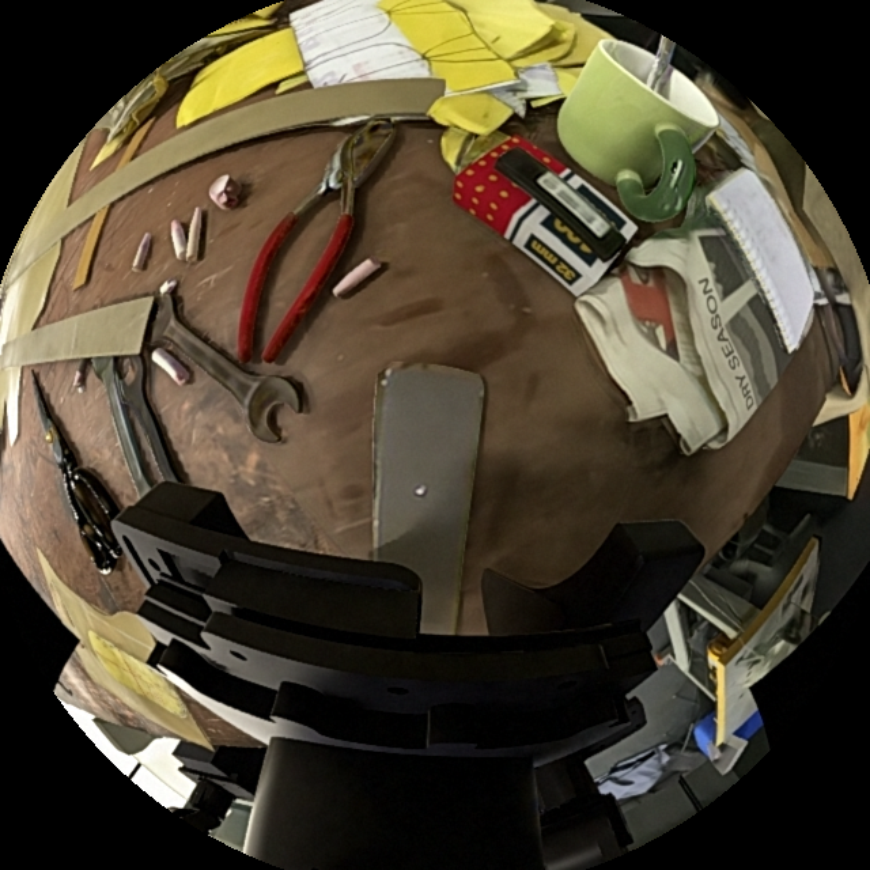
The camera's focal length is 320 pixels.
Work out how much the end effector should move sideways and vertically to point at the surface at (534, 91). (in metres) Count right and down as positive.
+0.080, -0.303
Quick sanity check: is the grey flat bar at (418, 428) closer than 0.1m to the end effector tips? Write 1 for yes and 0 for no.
1
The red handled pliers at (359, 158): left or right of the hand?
left
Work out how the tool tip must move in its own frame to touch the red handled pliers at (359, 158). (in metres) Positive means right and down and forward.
-0.037, -0.220, +0.080
